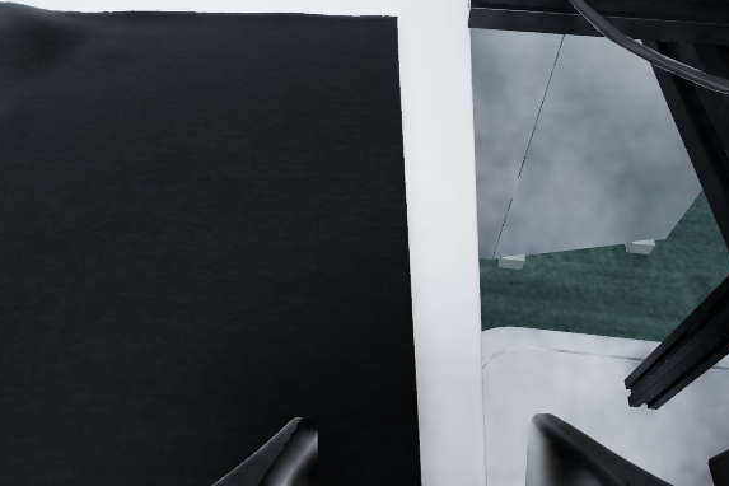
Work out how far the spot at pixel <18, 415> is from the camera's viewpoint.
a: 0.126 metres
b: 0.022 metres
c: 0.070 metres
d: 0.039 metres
a
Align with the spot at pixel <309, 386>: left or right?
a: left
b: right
a
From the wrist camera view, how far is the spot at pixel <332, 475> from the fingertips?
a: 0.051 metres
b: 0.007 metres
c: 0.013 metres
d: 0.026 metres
d
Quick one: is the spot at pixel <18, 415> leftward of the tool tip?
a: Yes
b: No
a
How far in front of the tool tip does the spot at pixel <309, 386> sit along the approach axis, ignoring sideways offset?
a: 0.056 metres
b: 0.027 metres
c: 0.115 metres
b
